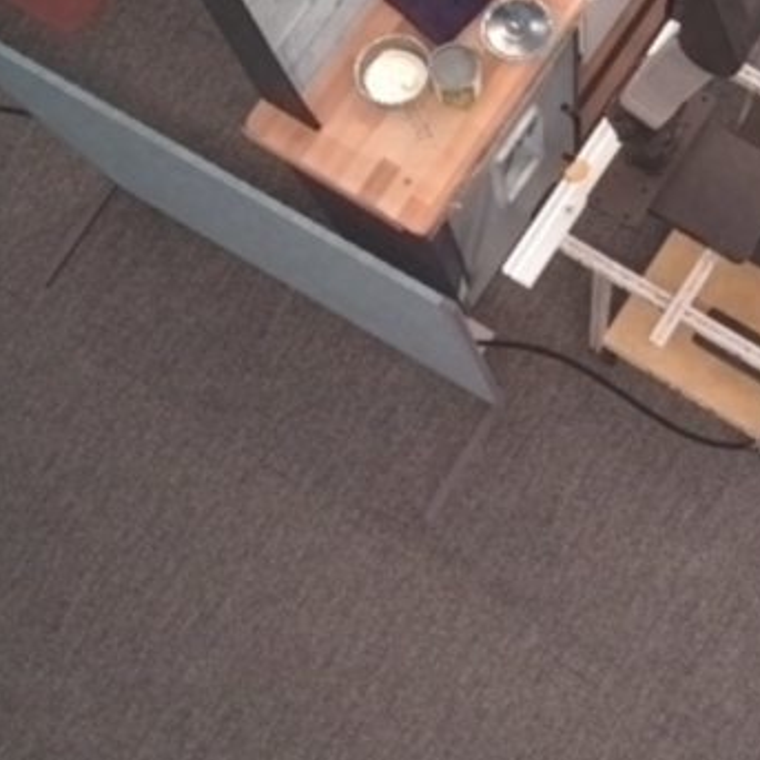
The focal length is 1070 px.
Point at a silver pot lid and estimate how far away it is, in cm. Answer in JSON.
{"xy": [519, 25], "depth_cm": 137.9}
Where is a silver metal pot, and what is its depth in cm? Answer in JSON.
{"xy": [402, 76], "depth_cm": 138.8}
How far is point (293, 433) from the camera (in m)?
1.84
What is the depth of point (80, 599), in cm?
180.4
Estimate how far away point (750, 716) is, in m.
1.70
